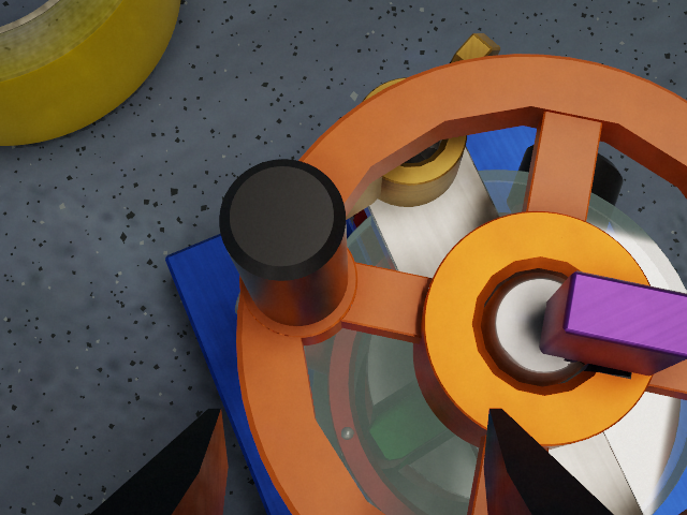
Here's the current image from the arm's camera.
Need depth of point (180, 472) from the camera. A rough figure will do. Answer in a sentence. Point (180, 472) is at a depth of 10 cm.
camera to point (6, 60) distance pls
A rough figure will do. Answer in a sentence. Point (6, 60) sits 27 cm from the camera.
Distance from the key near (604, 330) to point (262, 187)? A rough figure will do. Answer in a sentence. The real-world distance between point (262, 187) and the key near (604, 330) is approximately 5 cm.
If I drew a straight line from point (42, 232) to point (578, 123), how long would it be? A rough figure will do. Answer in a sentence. In the real scene, point (42, 232) and point (578, 123) are separated by 19 cm, point to point.
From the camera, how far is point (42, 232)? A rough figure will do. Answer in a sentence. Point (42, 232) is at a depth of 31 cm.
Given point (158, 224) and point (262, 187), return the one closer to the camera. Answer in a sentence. Looking at point (158, 224) and point (262, 187), what sits nearer the lens is point (262, 187).
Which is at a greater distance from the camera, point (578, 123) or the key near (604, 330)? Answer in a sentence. In terms of distance to the camera, between point (578, 123) and the key near (604, 330) the larger belongs to point (578, 123).
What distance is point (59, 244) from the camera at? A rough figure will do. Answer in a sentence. Point (59, 244) has a depth from the camera of 31 cm.
